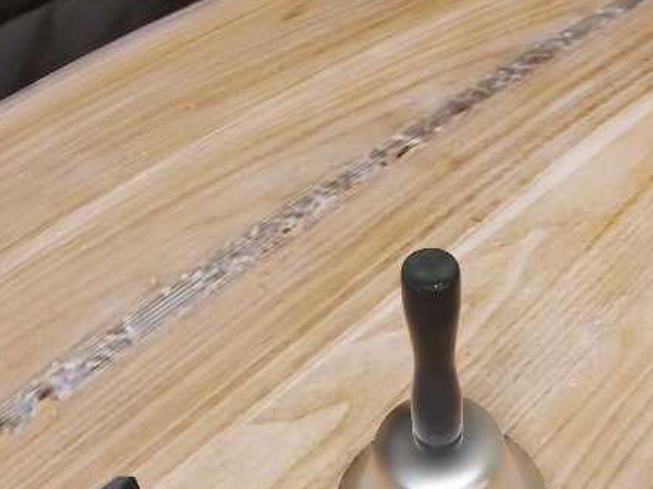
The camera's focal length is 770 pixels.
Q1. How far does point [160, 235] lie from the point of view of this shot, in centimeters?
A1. 39.0

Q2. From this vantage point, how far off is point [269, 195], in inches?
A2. 15.8

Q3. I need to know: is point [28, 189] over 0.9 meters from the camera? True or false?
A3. false

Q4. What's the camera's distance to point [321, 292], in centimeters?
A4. 34.7

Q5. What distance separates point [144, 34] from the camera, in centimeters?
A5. 55.9

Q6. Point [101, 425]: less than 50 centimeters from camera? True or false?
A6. true

